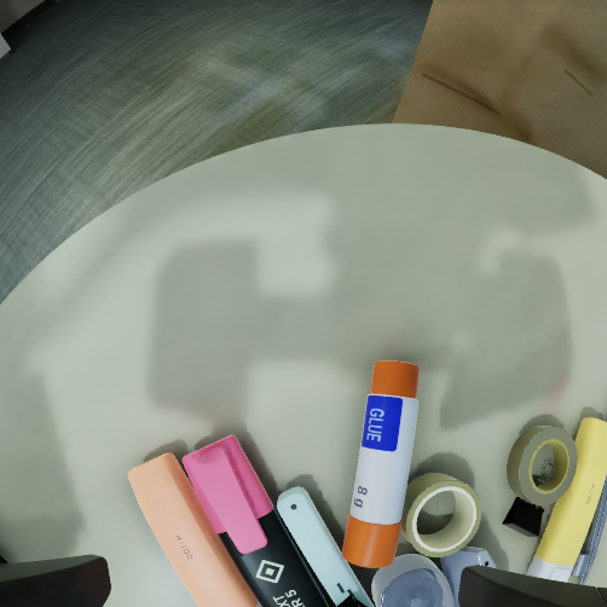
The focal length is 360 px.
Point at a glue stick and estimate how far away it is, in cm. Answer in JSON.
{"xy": [391, 428], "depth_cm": 12.6}
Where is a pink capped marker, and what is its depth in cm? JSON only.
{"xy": [296, 605], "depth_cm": 12.0}
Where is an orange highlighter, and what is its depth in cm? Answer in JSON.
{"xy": [165, 509], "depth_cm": 12.3}
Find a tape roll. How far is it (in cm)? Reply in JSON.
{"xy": [455, 541], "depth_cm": 12.4}
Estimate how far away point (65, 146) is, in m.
1.011
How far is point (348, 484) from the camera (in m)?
0.142
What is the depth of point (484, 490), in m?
0.143
